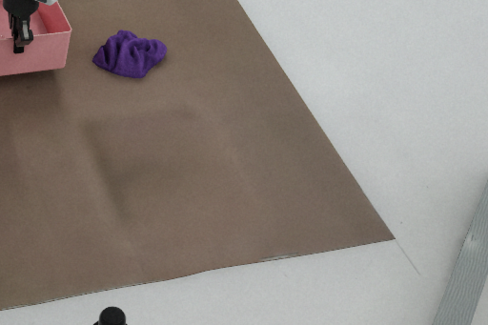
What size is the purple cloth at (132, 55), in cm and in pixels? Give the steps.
True span ≈ 13.9 cm
Edge pixels: (101, 45), (157, 63)
Span in the image = √((157 − 101)² + (63 − 45)²) = 59 px
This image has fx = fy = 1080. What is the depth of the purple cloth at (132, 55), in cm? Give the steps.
Depth = focal length × true span / span in the image = 1080 × 13.9 / 59 = 254.4 cm
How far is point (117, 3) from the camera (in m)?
2.666
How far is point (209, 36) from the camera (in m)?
2.589
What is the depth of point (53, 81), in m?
2.387
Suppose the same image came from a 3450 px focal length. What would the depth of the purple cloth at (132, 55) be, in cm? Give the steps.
Depth = focal length × true span / span in the image = 3450 × 13.9 / 59 = 812.8 cm
